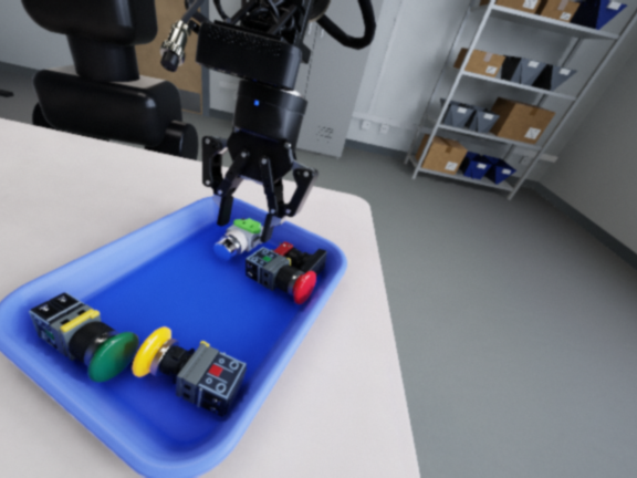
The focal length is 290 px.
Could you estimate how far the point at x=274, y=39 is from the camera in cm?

~21.7 centimeters

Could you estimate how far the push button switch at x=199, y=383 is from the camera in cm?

~20.1 centimeters

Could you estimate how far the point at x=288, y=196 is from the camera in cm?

~51.8 centimeters

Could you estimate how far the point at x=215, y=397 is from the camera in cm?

~19.9 centimeters

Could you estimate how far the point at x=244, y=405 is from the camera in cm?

~19.7 centimeters

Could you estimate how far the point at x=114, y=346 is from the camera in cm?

~20.1 centimeters

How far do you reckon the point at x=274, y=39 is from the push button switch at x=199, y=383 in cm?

~26.2 centimeters

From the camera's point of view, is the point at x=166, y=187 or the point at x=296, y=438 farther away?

The point at x=166, y=187

